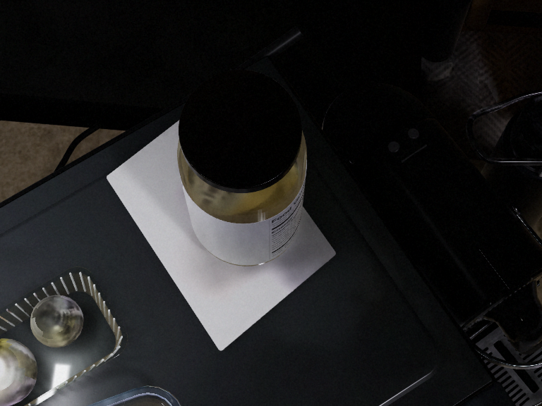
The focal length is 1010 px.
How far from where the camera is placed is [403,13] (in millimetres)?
2129

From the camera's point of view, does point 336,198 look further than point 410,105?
No

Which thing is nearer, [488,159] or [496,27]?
[488,159]

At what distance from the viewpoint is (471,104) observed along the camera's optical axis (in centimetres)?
137.5

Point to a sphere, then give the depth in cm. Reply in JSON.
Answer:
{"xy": [60, 317], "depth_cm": 71.6}

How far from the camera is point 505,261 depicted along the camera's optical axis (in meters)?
0.835

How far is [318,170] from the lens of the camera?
797 millimetres

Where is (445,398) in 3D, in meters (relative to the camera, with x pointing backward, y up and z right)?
(-0.739, -0.143, 0.127)

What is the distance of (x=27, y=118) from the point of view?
48.94 inches

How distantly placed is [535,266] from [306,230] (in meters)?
0.204

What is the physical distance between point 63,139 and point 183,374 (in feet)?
1.517

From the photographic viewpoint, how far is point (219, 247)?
0.711 meters

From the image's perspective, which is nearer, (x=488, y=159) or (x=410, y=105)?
(x=488, y=159)

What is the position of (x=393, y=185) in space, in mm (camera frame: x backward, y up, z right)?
(-872, 15, 105)

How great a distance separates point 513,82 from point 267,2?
38.8 centimetres

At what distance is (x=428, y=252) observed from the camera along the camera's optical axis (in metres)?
0.861

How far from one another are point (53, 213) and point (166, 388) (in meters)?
0.163

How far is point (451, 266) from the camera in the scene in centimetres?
85.0
